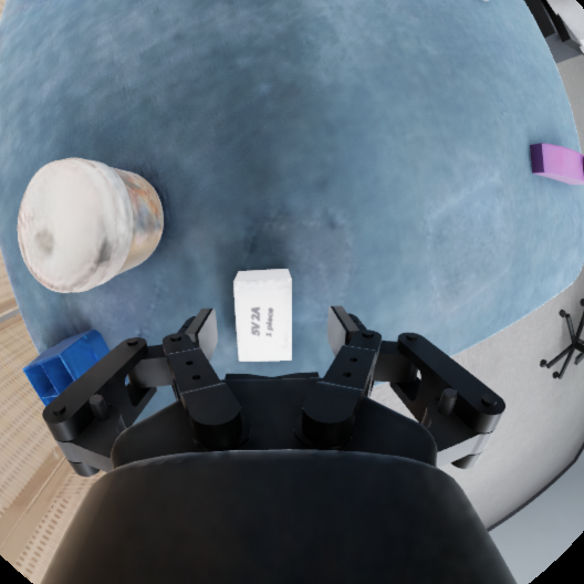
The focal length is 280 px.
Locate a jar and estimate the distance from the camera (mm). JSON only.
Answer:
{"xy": [147, 216], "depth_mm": 143}

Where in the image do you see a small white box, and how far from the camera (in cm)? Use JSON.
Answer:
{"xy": [254, 339], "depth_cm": 17.9}

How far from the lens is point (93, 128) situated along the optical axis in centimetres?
15.0

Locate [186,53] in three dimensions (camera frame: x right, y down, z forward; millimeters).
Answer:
(-79, -179, 141)

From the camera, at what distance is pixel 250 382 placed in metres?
0.083

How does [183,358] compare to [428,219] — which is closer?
[183,358]

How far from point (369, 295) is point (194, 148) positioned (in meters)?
0.171

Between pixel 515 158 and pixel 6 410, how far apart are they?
1.033m

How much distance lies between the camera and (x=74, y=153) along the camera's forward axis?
0.502 feet

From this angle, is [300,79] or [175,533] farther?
[300,79]

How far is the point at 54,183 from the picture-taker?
0.089 meters

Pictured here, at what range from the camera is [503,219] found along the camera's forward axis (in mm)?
203

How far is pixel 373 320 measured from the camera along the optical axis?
216 mm

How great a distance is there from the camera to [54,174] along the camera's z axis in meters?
0.088

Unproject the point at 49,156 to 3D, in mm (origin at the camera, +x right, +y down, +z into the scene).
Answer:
(-209, -112, 149)

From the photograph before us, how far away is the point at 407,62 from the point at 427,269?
0.177 meters

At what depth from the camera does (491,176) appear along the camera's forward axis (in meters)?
0.190

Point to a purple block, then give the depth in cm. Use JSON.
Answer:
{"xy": [559, 168], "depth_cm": 16.5}

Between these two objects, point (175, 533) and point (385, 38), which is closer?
point (175, 533)

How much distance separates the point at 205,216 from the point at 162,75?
0.394ft
